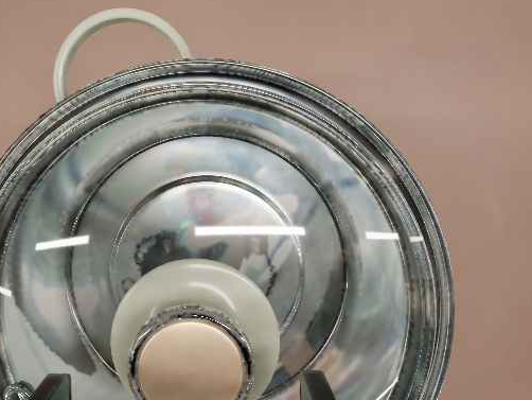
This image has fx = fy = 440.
1. For the gripper to line up with the spot at pixel x=471, y=159, what vertical move in the end effector's frame is needed?
0.085 m up
2. In the approach direction, what's the distance between the fingertips and the spot at pixel x=471, y=159?
0.196 m
3. left shift needed to align gripper with the spot at pixel x=471, y=159? Yes or no?
no
